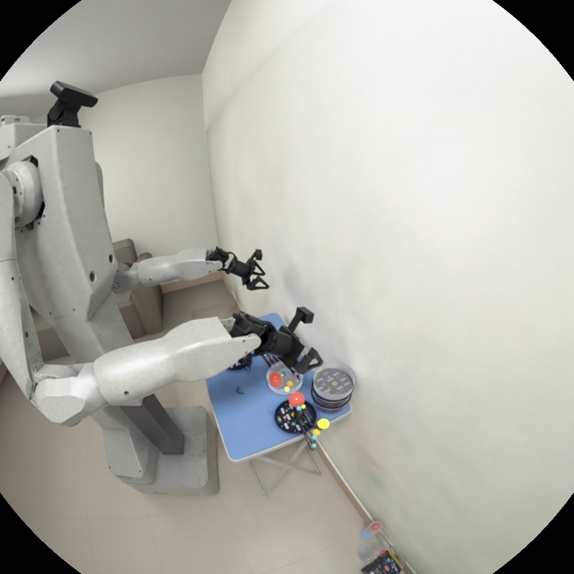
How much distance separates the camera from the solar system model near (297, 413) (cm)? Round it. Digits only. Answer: 60
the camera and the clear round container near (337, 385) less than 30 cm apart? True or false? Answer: False
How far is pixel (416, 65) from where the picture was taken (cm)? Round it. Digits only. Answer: 23
